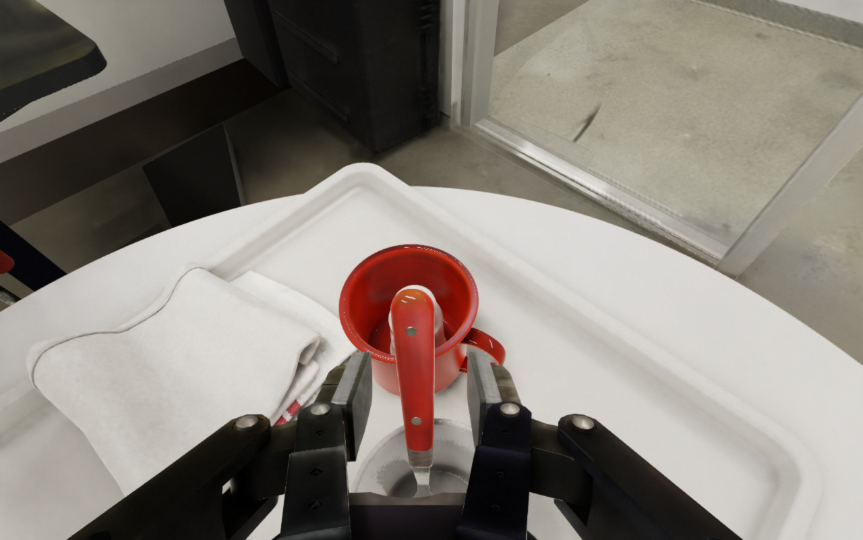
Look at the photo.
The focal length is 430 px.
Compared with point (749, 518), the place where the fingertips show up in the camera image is higher.
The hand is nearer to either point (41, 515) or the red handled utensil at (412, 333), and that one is the red handled utensil at (412, 333).
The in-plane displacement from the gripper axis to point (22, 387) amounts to 0.292 m left and 0.080 m down.
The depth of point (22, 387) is 0.312 m.
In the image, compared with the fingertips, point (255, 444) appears lower.
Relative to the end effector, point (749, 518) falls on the right.
